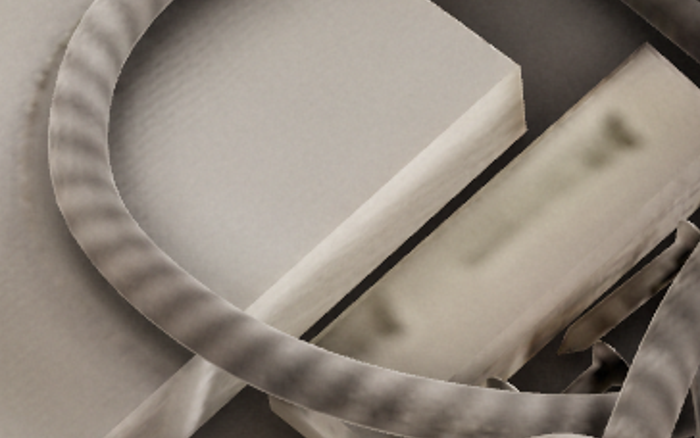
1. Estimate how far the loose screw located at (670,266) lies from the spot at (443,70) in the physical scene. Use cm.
about 3.7 cm
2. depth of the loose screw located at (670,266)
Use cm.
about 52.5 cm
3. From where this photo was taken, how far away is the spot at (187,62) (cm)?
about 53.6 cm
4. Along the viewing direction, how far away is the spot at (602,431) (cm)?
about 50.5 cm
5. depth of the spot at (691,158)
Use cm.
about 52.9 cm
